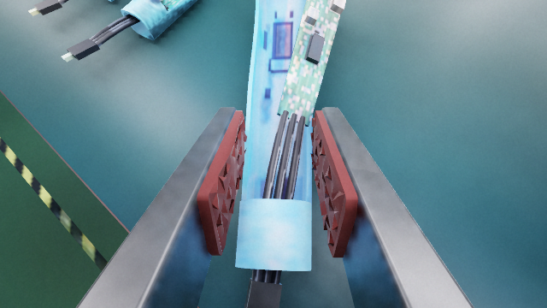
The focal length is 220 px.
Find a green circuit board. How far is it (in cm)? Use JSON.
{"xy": [321, 26], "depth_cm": 8.6}
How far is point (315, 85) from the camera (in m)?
0.078
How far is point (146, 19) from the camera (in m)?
0.128
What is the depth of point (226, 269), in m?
0.089
